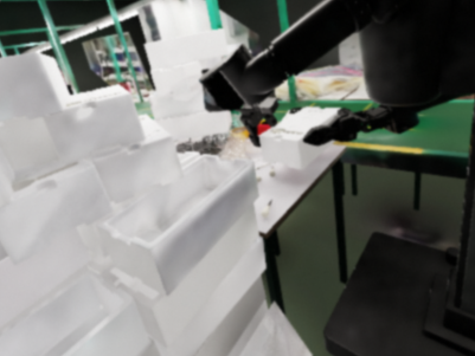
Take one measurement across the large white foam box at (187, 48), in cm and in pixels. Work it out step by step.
True span ≈ 32.5 cm
Endpoints: (148, 57), (225, 41)
Apparent span = √((225 - 148)² + (57 - 41)²) = 79 px
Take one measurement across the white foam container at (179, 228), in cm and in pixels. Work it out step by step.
True span ≈ 34.9 cm
Endpoints: (118, 269), (256, 177)
Apparent span = √((256 - 118)² + (269 - 177)²) = 166 px
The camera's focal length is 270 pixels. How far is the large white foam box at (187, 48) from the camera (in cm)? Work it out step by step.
Distance = focal length · true span / apparent span = 270 · 32.5 / 79 = 111.1 cm
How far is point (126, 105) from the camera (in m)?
0.576
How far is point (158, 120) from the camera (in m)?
1.211
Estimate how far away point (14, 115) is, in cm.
46.4
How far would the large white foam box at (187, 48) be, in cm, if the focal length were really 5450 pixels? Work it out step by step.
Distance = focal length · true span / apparent span = 5450 · 32.5 / 79 = 2242.1 cm
